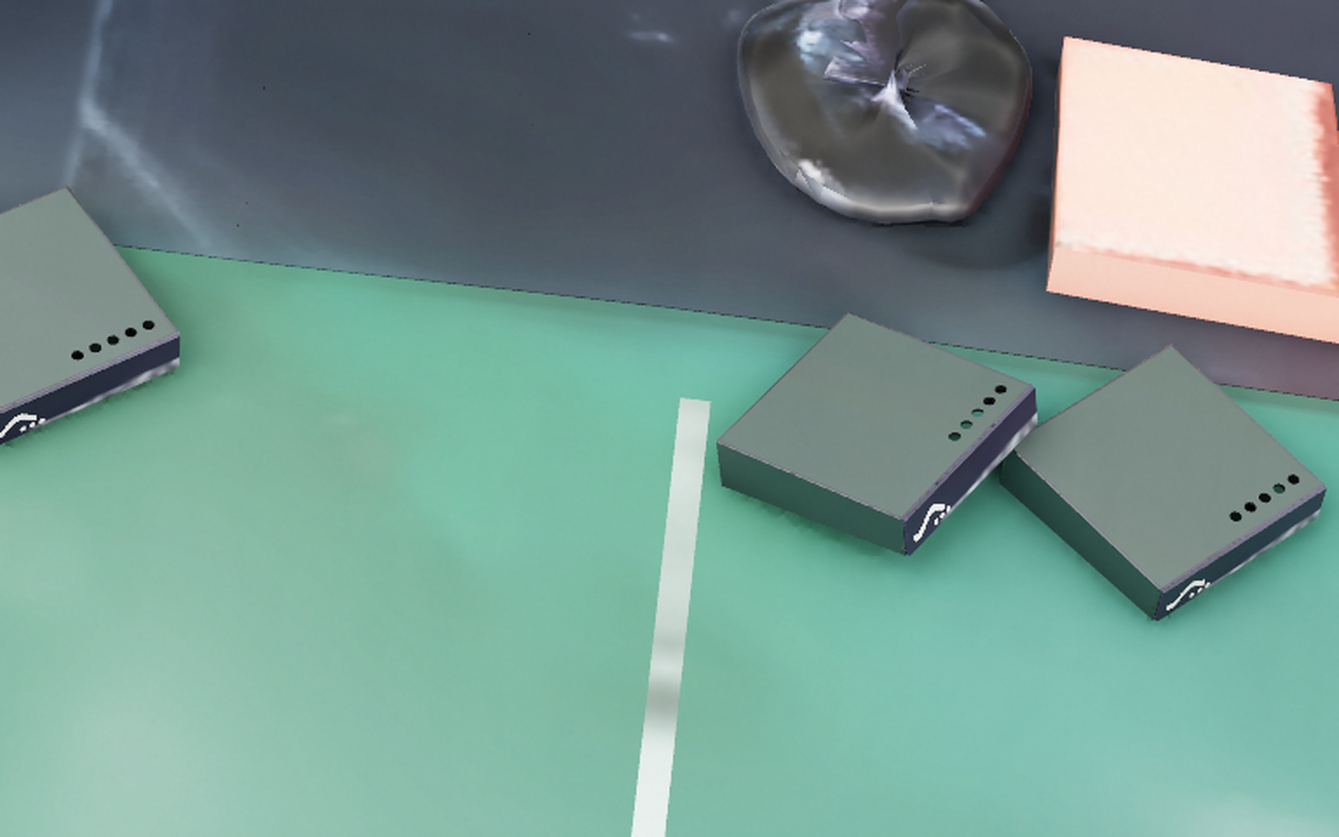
### Jaw opening for the housing at pixel (862, 429)?
0.11 meters.

### How far back from the lens is the housing at pixel (862, 429)?
2.38 meters.

